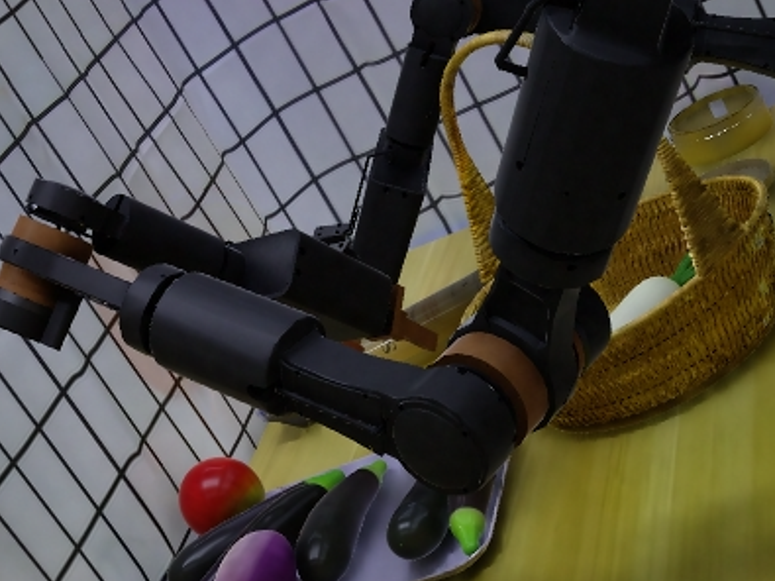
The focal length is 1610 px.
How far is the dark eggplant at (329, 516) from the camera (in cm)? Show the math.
True span ≈ 4.0 cm
Edges: (312, 509), (360, 529)
Span in the image = √((360 − 312)² + (529 − 509)²) = 52 px
Distance = focal length × true span ÷ span in the image = 1610 × 4.0 ÷ 52 = 123.8 cm
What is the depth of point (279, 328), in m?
0.91
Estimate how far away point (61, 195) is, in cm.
99.6
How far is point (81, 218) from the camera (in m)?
1.00
